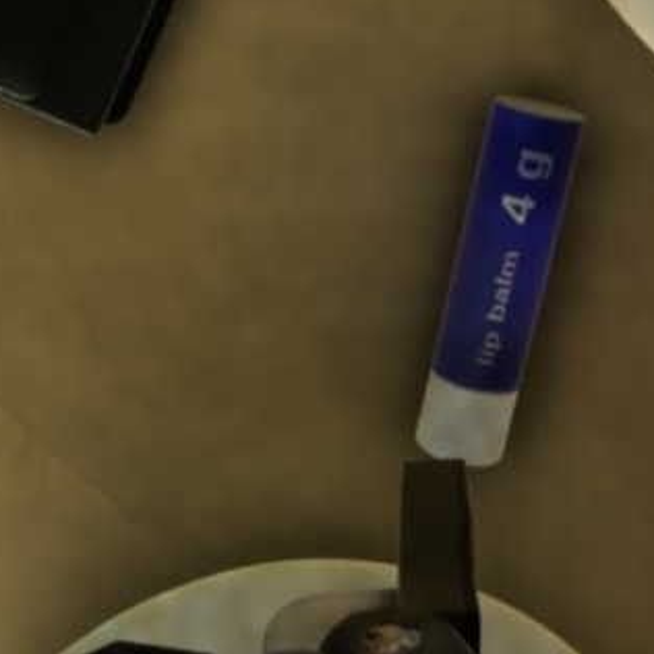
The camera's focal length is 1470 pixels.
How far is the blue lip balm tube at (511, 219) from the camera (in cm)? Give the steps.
Physical size: about 4.8 cm
Endpoints: (477, 361), (541, 101)
Size in pixels = sqrt((541 - 477)^2 + (361 - 101)^2) = 268 px
Distance = focal length * physical size / size in pixels = 1470 * 4.8 / 268 = 26.3 cm
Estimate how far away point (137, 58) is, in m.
0.26
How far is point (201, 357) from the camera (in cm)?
28.1
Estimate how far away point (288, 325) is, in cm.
28.0
